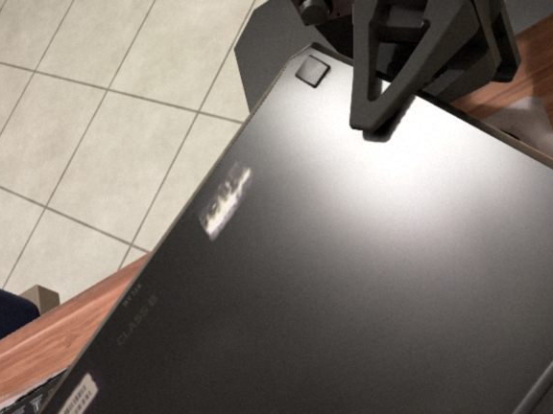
1. depth from camera for pixel x=41, y=223
2.060 metres
2. Need depth of pixel x=426, y=196 from the camera.
0.373 metres
3. How far away does pixel x=531, y=378 sit from the point where this was shot?
0.313 metres
4. distance camera pixel x=459, y=278
0.347 metres
5. Does pixel x=124, y=320 lie farther from the camera than pixel x=172, y=168? (Y/N)
N
6. Does pixel x=454, y=71 sit beyond the 0.3 metres mark from the camera? (Y/N)
Y
